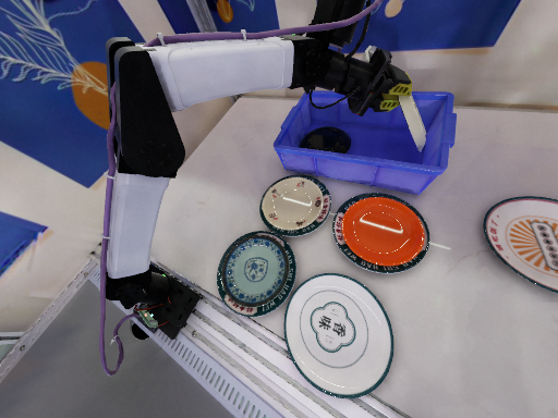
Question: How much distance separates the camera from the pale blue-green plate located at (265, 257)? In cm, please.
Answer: ~42.9 centimeters

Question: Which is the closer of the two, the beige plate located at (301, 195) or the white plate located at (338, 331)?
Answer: the white plate

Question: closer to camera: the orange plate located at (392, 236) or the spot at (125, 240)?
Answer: the spot at (125, 240)

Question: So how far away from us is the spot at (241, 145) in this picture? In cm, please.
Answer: ~67.3 centimeters

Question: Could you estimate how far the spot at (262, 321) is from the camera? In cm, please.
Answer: ~37.7 centimeters

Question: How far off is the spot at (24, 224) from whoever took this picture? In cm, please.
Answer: ~44.1 centimeters

